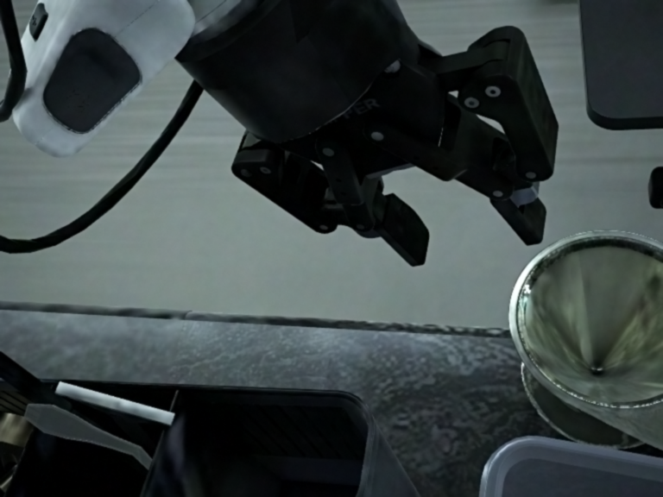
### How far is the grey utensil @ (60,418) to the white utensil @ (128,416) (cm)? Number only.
3.6

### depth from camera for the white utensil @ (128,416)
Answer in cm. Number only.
34.3

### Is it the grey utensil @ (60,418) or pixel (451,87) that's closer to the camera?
pixel (451,87)

